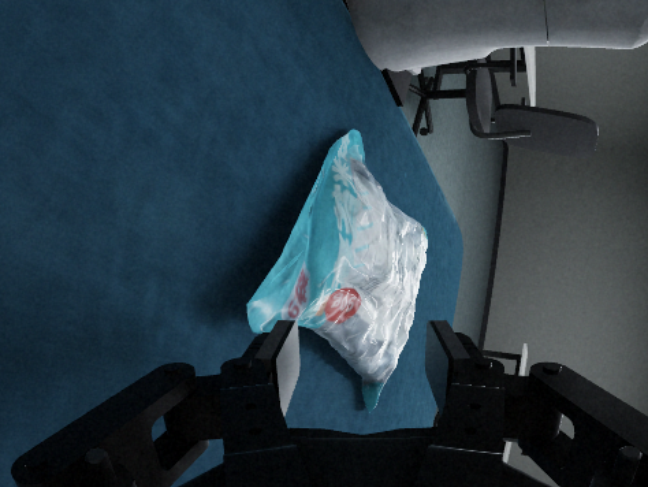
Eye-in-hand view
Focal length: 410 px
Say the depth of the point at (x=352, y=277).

I'd estimate 236 millimeters.

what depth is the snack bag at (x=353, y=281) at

Roughly 240 millimeters.

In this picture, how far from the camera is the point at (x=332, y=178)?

248 millimeters from the camera.

